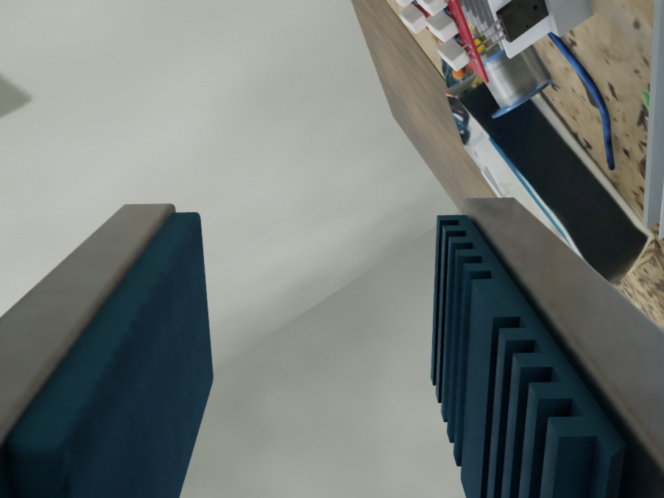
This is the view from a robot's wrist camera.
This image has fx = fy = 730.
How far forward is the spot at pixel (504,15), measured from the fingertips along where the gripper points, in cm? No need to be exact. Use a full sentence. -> Measured along the approach axis, the fingertips are short of the spot at pixel (504,15) by 36 cm.
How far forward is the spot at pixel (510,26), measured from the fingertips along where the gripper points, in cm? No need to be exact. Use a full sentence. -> Measured along the approach axis, the fingertips are short of the spot at pixel (510,26) by 36 cm.
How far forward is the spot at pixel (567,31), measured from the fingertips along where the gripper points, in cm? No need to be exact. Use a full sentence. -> Measured along the approach axis, the fingertips are short of the spot at pixel (567,31) by 37 cm.
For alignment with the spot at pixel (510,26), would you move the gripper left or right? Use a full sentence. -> The spot at pixel (510,26) is positioned to the gripper's right.
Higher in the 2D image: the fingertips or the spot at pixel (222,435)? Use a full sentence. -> In the 2D image, the fingertips appear higher than the spot at pixel (222,435).
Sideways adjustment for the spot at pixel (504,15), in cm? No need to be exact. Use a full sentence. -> The left/right gap between the gripper fingers and the spot at pixel (504,15) measures 10 cm to the right.
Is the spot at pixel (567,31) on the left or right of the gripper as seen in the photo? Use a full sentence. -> The side of the gripper that the spot at pixel (567,31) is on is the right.
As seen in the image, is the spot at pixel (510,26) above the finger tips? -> Yes.
